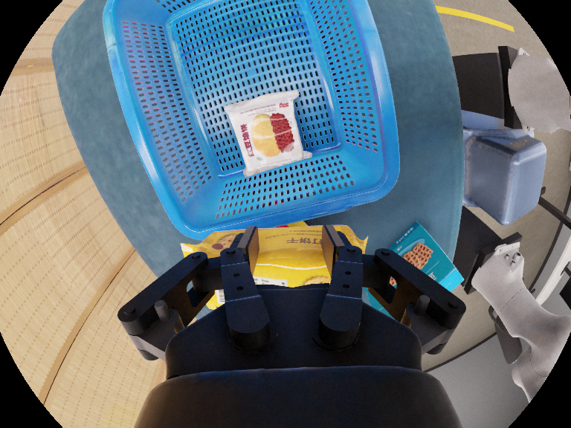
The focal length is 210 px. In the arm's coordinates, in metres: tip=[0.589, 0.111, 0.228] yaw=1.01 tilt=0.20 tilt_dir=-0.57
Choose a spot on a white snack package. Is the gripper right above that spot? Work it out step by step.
White snack package: at (269, 114)
Where the gripper would land: (288, 172)
Gap right in the image ~ -0.022 m
Gap up in the image ~ 0.078 m
Image right, in the arm's axes = (cos(yaw), sin(yaw)) = (cos(1.01), sin(1.01)) = (0.532, 0.847)
Image up, in the arm's axes = (-sin(yaw), cos(yaw)) = (-0.847, 0.532)
Move = gap right * image right + gap up * image up = -0.022 * (0.532, 0.847) + 0.078 * (-0.847, 0.532) = (-0.078, 0.023) m
Goal = tip + move = (0.589, 0.111) + (-0.078, 0.023) = (0.511, 0.134) m
Distance to move = sqrt((-0.078)**2 + 0.023**2) = 0.081 m
Lined up (within 0.02 m)? 0.081 >= 0.02, so no
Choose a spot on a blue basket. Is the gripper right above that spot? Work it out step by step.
Blue basket: at (205, 201)
Where the gripper would land: (288, 172)
Gap right in the image ~ -0.111 m
Gap up in the image ~ -0.026 m
Image right, in the arm's axes = (cos(yaw), sin(yaw)) = (cos(1.01), sin(1.01)) = (0.532, 0.847)
Image up, in the arm's axes = (-sin(yaw), cos(yaw)) = (-0.847, 0.532)
Move = gap right * image right + gap up * image up = -0.111 * (0.532, 0.847) + (-0.026) * (-0.847, 0.532) = (-0.037, -0.108) m
Goal = tip + move = (0.589, 0.111) + (-0.037, -0.108) = (0.552, 0.003) m
Distance to move = sqrt((-0.037)**2 + (-0.108)**2) = 0.114 m
Lined up (within 0.02 m)? 0.114 >= 0.02, so no
